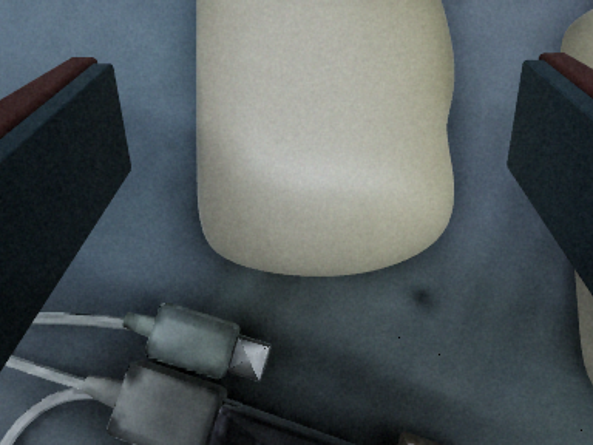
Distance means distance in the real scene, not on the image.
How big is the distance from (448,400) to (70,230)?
0.089 m

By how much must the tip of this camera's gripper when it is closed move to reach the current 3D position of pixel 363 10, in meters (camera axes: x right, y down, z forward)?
(0.010, -0.022, 0.014)

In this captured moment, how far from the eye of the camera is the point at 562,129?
8.1 cm

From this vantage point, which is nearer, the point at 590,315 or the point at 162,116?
the point at 590,315

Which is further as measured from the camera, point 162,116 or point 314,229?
point 162,116

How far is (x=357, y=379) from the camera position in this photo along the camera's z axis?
133mm

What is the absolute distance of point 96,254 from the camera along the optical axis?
0.141 m

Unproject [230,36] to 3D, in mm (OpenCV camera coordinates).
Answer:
(-14, -40, 128)

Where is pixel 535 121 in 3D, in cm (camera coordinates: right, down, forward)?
(3.7, -1.6, 9.2)

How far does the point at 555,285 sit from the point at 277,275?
0.205 feet

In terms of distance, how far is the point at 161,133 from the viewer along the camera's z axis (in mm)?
144

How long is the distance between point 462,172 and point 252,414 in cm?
7.1

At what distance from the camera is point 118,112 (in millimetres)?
103

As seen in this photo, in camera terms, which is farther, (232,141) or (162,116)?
(162,116)

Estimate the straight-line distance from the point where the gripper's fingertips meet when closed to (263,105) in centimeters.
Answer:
1.7

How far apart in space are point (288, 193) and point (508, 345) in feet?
0.196

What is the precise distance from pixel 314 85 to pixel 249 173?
2.3cm

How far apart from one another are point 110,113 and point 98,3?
0.216ft

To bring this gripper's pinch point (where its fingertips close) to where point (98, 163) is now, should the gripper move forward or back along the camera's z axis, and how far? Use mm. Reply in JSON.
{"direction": "back", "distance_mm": 18}

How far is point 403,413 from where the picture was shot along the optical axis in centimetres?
13.1

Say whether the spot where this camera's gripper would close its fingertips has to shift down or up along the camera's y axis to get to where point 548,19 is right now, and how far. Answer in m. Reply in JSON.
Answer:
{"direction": "up", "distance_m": 0.026}

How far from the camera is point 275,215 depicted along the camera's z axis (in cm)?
12.3

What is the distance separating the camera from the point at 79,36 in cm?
15.0

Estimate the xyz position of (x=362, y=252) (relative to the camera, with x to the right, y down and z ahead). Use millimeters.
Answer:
(14, 6, 126)

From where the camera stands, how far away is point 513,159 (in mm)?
103
